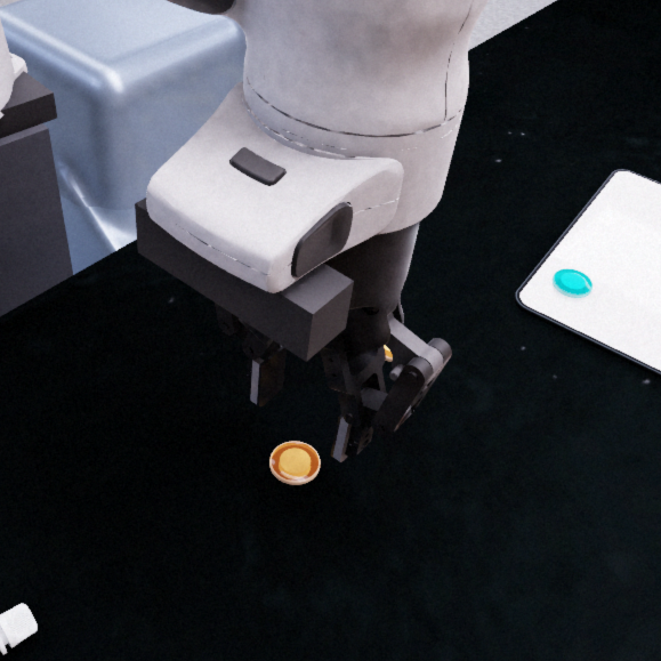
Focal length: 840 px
Of the small orange disc at (288, 467) and the small teal disc at (578, 285), the camera is farther from the small teal disc.
From the look of it, pixel (195, 308) is 58 cm from the camera.
A string stretched from pixel (526, 340) to the small teal disc at (578, 285) would measure 7 cm.
